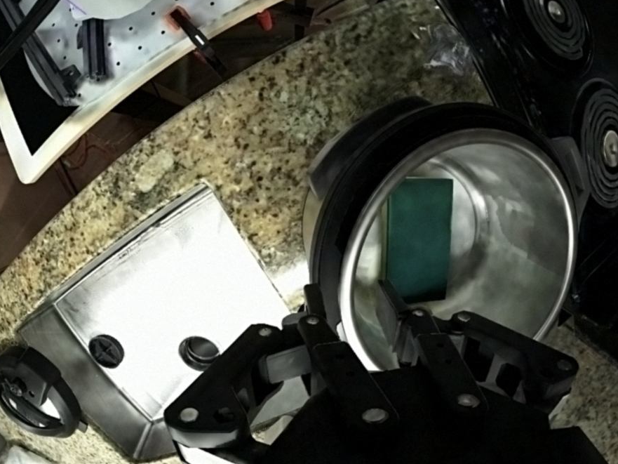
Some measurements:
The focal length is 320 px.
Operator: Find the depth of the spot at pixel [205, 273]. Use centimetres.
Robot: about 55.8 centimetres
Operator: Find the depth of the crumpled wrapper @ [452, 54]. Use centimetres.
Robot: about 33.5 centimetres
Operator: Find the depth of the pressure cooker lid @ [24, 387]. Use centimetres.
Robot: about 35.8 centimetres
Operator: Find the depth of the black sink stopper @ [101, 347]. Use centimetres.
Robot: about 56.0 centimetres
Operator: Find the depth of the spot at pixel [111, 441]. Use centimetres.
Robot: about 48.5 centimetres
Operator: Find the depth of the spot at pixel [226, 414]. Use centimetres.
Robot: about 7.3 centimetres
